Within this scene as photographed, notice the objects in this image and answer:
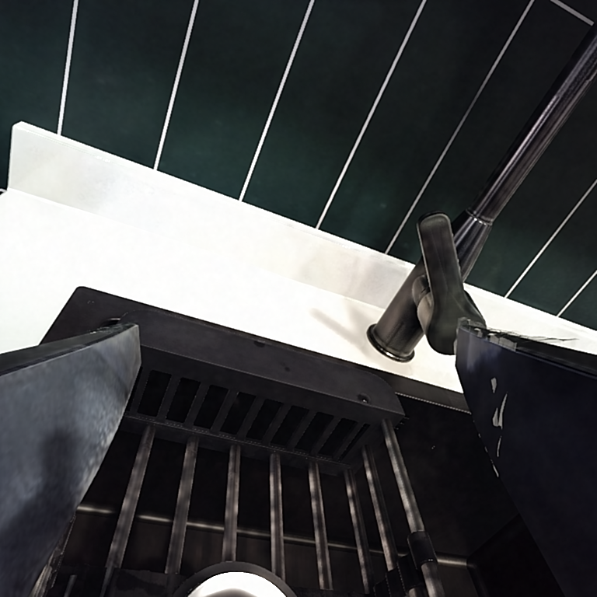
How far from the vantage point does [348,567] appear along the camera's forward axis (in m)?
0.443

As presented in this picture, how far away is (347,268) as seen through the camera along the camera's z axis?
43.0 cm

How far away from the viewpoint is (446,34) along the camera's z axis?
13.25 inches

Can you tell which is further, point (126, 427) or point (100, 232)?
point (100, 232)

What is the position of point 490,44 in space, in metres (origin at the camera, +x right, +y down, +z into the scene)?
(0.152, -0.201, 0.343)

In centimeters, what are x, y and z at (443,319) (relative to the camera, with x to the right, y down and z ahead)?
(10.2, 1.5, 30.5)

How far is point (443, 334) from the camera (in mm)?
312

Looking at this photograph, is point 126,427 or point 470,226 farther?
point 470,226

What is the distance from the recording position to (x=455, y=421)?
0.368m

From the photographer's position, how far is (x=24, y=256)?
30.1 cm

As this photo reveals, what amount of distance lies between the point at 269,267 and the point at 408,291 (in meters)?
0.135

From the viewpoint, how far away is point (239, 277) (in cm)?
39.6

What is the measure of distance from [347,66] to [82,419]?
1.136 ft

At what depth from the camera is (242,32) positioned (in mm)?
325

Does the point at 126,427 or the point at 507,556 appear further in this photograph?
the point at 507,556

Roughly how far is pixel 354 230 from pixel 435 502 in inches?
11.15

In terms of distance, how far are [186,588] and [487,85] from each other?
0.415m
